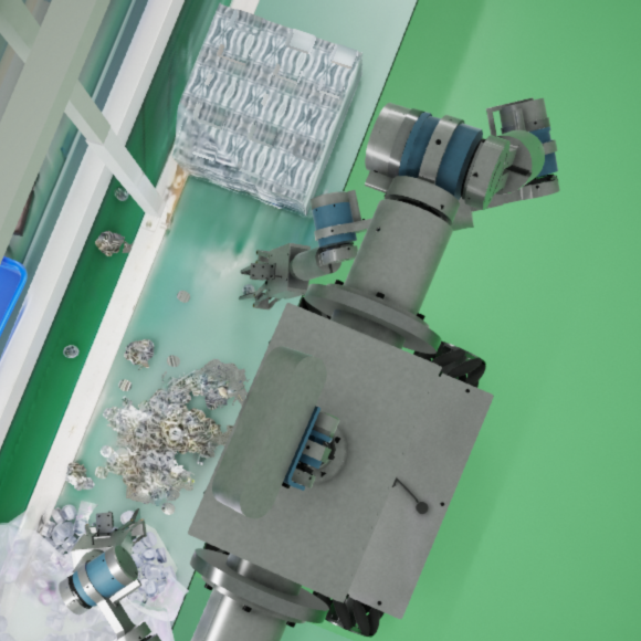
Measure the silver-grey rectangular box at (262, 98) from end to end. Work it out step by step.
Actual size ≈ 30.4 cm
Endpoints: (233, 180), (289, 27)
Apparent size = √((289 - 233)² + (180 - 27)²) = 163 px
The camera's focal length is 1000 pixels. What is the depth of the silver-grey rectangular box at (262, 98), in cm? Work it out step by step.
Depth = focal length × actual size / apparent size = 1000 × 30.4 / 163 = 186.5 cm
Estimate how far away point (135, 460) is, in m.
1.86
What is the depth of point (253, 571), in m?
1.10
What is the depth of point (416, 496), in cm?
227.5
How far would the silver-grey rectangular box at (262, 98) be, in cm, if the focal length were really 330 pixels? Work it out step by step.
Depth = focal length × actual size / apparent size = 330 × 30.4 / 163 = 61.5 cm
